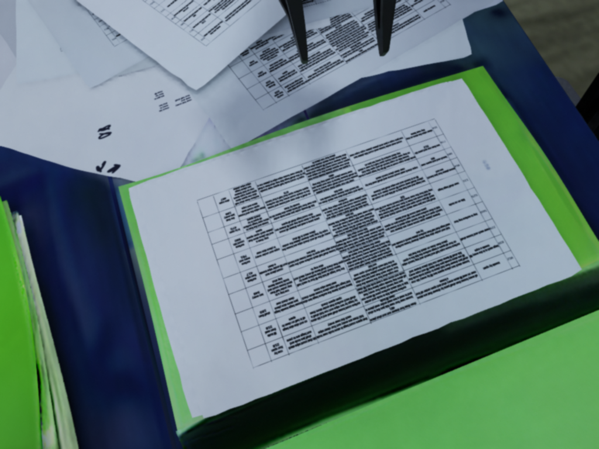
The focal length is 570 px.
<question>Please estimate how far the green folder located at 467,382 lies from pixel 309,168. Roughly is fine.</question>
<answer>~0.23 m.</answer>
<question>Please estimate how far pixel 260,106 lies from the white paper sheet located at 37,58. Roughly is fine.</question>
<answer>~0.24 m.</answer>
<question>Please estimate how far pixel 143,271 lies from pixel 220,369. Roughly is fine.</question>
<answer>~0.11 m.</answer>
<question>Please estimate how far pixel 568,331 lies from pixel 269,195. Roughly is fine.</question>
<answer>~0.27 m.</answer>
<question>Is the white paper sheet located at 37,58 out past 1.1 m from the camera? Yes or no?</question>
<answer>No.</answer>
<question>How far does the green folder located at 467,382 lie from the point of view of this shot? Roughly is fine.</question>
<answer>~0.42 m.</answer>
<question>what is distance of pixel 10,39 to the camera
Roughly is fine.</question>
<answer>~0.60 m.</answer>
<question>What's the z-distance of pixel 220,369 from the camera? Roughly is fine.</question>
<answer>~0.45 m.</answer>
